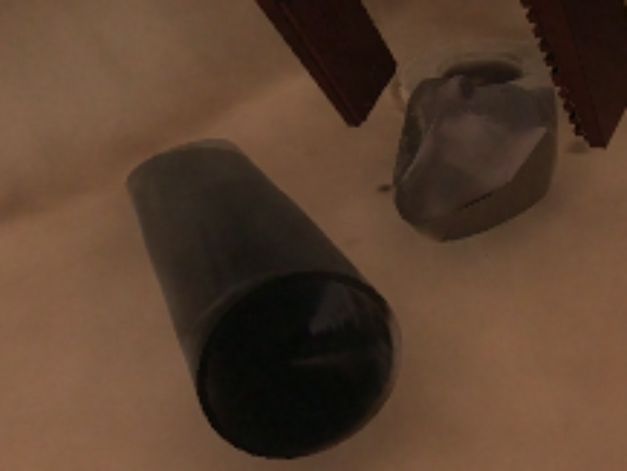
Q1. how far apart the spot at x=169, y=131 and the dark tube at x=238, y=273
(Unit: metres) Digits only.
A1. 0.140

Q2. Give me the depth of the dark tube at x=238, y=273. (Unit: metres) Digits only.
A2. 0.137

Q3. Measure how much further back the spot at x=169, y=131 is relative to the spot at x=478, y=134. (Unit: metres) Digits only.
A3. 0.057

Q4. The spot at x=15, y=460 — depth in metres? Digits only.
A4. 0.164

Q5. Depth to the spot at x=177, y=93, please. (Unit: metres) Digits only.
A5. 0.273

Q6. Estimate the distance between the camera and the spot at x=515, y=128. (Unit: metres) Digits only.
A6. 0.214

Q7. The spot at x=273, y=244 from the spot at x=15, y=460, distance in metres? Digits only.
A7. 0.068

